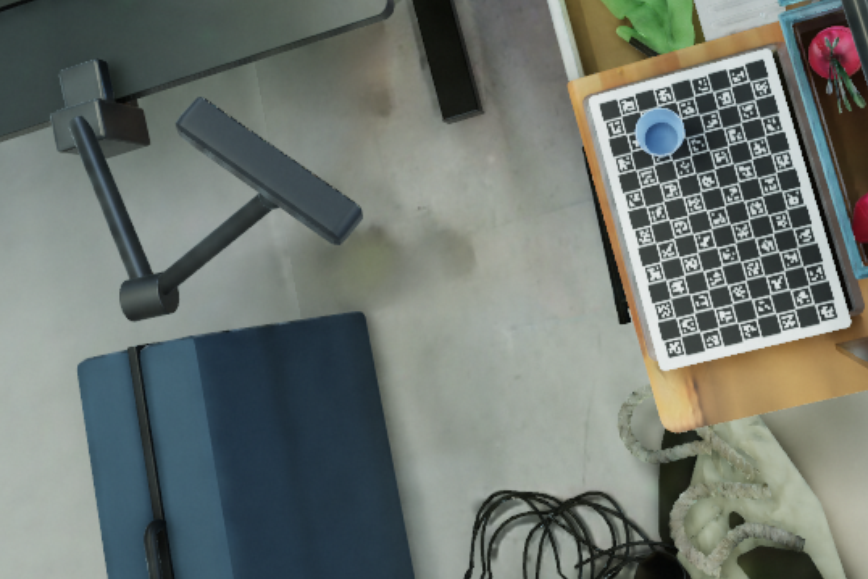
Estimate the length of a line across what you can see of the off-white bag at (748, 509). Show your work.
Actual size ≈ 23.3 cm
Opposite edges: (666, 543), (808, 486)
Size in the image = √((808 - 666)² + (543 - 486)²) = 153 px
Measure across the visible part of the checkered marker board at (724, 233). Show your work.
Actual size ≈ 29.8 cm
Opposite edges: (681, 72), (756, 348)
Size in the image = √((756 - 681)² + (348 - 72)²) = 286 px
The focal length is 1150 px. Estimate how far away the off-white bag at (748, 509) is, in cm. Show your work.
Depth = focal length × actual size / size in the image = 1150 × 23.3 / 153 = 175.1 cm
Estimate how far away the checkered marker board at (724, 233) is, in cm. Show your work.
Depth = focal length × actual size / size in the image = 1150 × 29.8 / 286 = 119.8 cm
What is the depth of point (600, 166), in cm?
127.5
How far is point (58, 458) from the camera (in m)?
2.008
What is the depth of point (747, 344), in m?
1.187
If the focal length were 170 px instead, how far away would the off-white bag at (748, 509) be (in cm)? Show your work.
Depth = focal length × actual size / size in the image = 170 × 23.3 / 153 = 25.9 cm
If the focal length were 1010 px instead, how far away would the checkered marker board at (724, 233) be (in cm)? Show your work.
Depth = focal length × actual size / size in the image = 1010 × 29.8 / 286 = 105.2 cm
